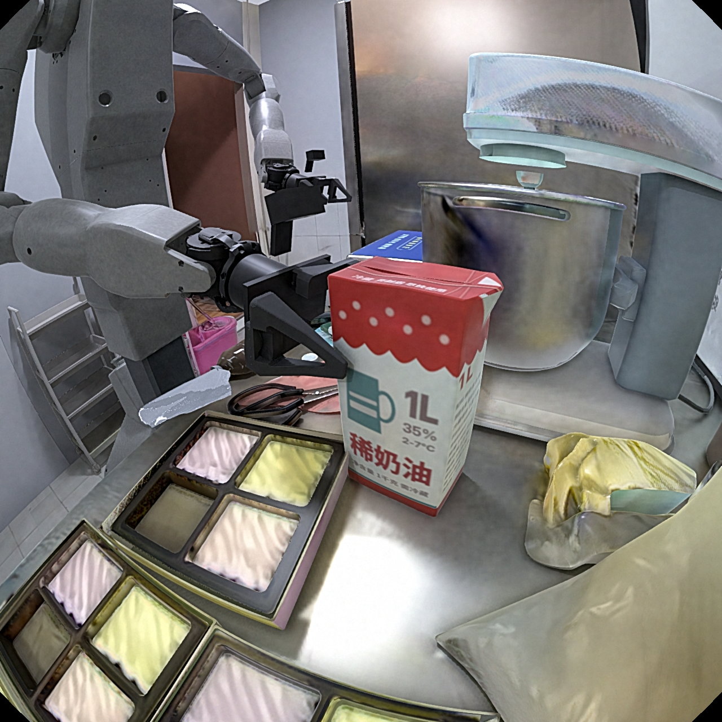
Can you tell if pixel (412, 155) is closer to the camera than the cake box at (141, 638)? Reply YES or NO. NO
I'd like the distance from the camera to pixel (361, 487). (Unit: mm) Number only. 302
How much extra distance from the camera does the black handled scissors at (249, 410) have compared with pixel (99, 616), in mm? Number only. 255
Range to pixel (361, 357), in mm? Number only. 229
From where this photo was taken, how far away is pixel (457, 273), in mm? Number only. 210
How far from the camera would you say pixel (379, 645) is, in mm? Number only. 173
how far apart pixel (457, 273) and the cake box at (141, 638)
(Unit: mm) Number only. 337
